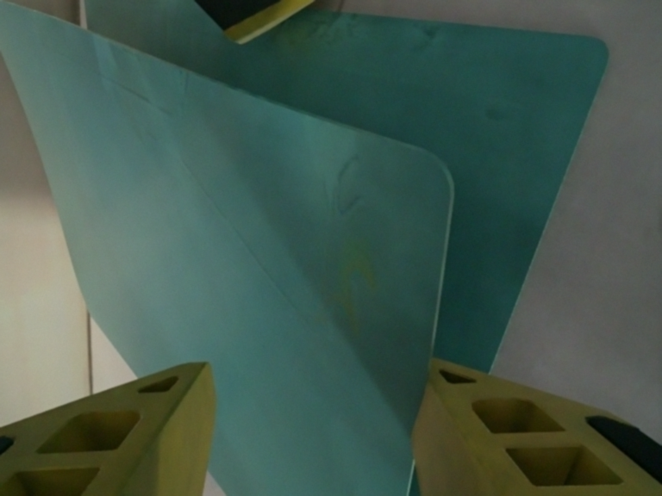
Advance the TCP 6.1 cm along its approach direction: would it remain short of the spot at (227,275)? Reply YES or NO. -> NO
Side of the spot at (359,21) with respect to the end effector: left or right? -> Right
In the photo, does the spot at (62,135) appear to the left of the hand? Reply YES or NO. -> YES
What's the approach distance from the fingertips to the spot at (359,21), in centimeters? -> 8 cm
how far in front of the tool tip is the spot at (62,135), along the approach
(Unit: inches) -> 6 in
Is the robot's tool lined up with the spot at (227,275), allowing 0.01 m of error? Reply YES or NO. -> NO
